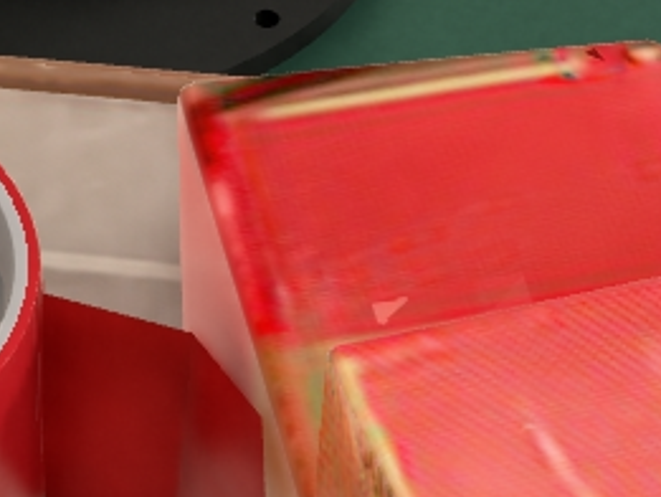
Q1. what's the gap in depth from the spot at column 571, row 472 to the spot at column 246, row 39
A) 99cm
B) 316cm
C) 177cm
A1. A

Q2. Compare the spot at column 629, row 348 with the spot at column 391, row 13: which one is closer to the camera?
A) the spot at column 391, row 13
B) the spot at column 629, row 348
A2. B

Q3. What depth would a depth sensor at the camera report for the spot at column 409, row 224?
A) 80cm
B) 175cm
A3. A

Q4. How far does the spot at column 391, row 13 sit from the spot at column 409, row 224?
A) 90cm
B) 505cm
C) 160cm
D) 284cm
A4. A

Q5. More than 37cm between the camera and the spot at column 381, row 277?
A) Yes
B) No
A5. A

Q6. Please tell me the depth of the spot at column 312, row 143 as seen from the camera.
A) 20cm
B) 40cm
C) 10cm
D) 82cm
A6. D

